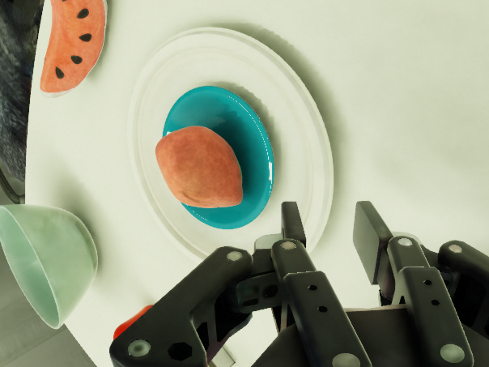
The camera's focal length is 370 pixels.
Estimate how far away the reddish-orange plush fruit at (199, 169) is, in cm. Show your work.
Actual span ≈ 5.1 cm
Edges: (184, 128), (214, 207)
Span in pixels = sqrt((214 - 184)^2 + (207 - 128)^2) = 85 px
Distance = focal length * actual span / span in pixels = 370 * 5.1 / 85 = 22.2 cm
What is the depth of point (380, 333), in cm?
8.6
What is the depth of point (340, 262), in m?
0.231
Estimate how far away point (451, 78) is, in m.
0.153
